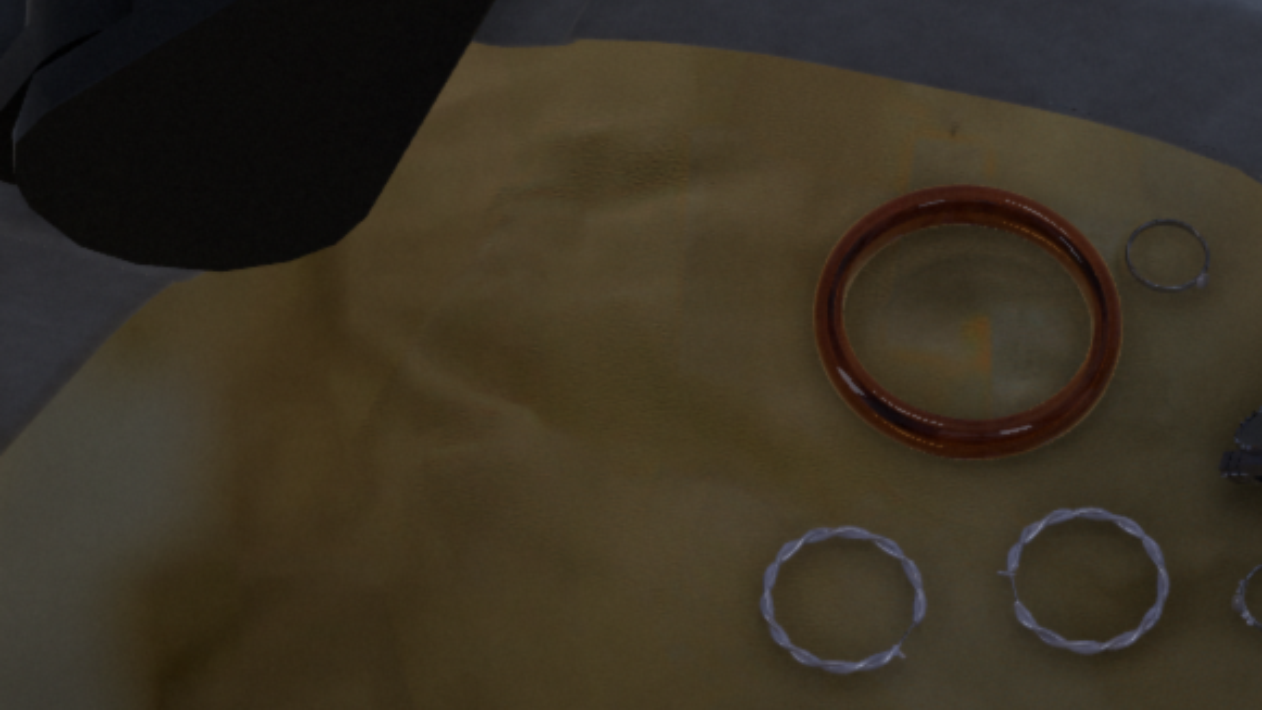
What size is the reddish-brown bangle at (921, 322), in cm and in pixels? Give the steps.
Actual span ~ 7.5 cm
Edge pixels: (812, 322), (1122, 322)
Apparent span = 1122 - 812 = 310 px
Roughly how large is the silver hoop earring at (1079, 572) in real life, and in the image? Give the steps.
Actual span ~ 3.8 cm
Edge pixels: (1029, 523), (1140, 633)
Apparent span = sqrt((1140 - 1029)**2 + (633 - 523)**2) = 156 px
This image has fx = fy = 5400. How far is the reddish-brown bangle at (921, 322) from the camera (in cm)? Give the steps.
Distance = focal length * actual span / apparent span = 5400 * 7.5 / 310 = 130.6 cm
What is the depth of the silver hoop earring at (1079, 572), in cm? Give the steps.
Distance = focal length * actual span / apparent span = 5400 * 3.8 / 156 = 131.5 cm
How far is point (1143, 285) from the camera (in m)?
1.317
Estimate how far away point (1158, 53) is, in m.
0.927
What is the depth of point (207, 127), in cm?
91.0
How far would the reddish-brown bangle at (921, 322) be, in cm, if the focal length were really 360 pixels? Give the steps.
Distance = focal length * actual span / apparent span = 360 * 7.5 / 310 = 8.7 cm
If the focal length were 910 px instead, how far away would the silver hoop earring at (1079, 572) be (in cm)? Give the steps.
Distance = focal length * actual span / apparent span = 910 * 3.8 / 156 = 22.2 cm
